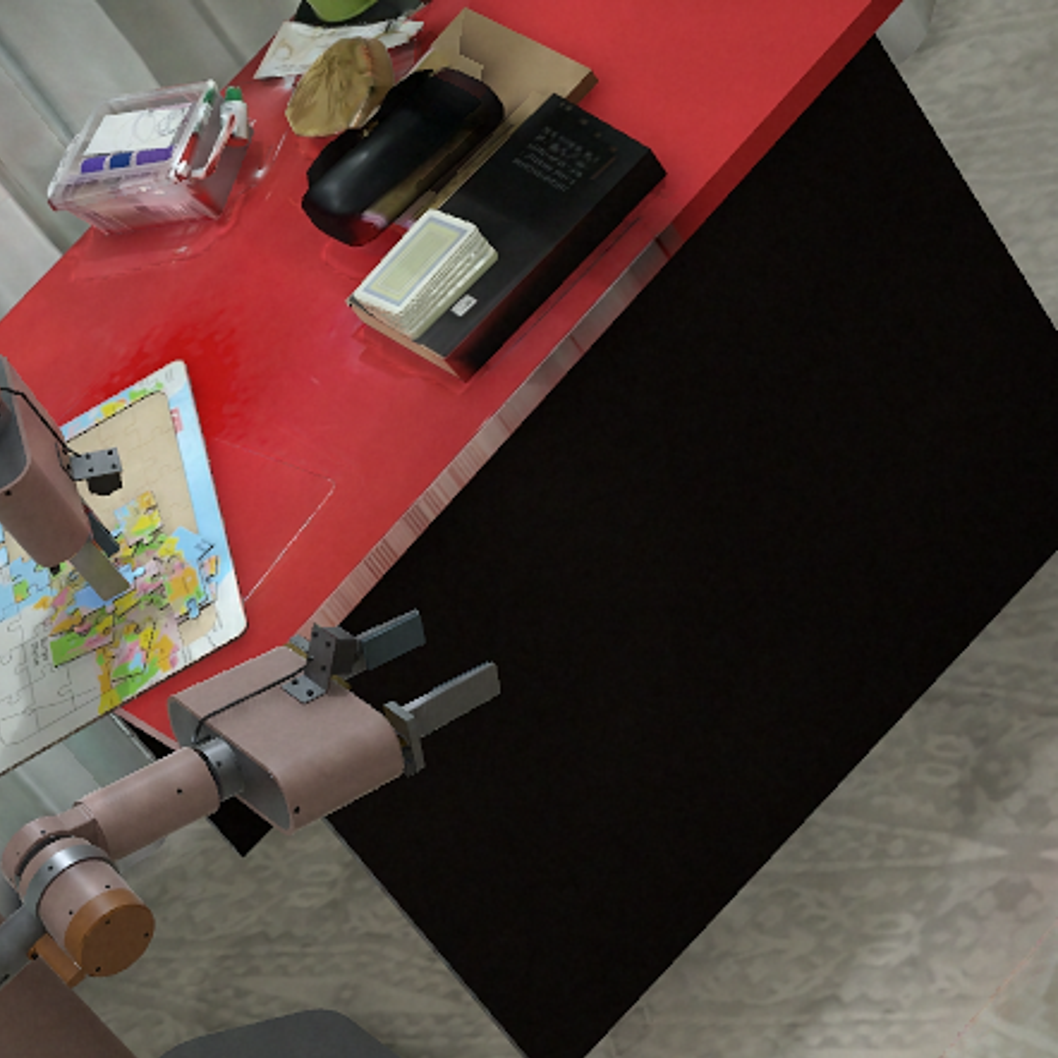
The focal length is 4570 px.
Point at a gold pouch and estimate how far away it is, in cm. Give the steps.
Position in the image: (345, 84)
Edges: (302, 136), (380, 40)
Apparent size = sqrt((380 - 302)^2 + (136 - 40)^2) = 124 px
True size ≈ 9.7 cm
Depth = focal length * true size / apparent size = 4570 * 9.7 / 124 = 357.5 cm
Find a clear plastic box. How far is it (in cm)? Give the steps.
Position in the image: (192, 168)
Edges: (140, 90), (159, 227)
Apparent size = sqrt((159 - 140)^2 + (227 - 90)^2) = 138 px
True size ≈ 11.2 cm
Depth = focal length * true size / apparent size = 4570 * 11.2 / 138 = 370.9 cm
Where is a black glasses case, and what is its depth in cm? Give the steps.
Position in the image: (439, 135)
Edges: (321, 232), (483, 84)
Apparent size = sqrt((483 - 321)^2 + (232 - 84)^2) = 219 px
True size ≈ 16.2 cm
Depth = focal length * true size / apparent size = 4570 * 16.2 / 219 = 338.1 cm
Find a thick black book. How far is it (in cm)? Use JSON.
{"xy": [556, 156], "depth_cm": 330.9}
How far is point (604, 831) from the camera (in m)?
3.44
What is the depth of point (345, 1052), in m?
3.60
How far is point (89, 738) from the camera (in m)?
3.84
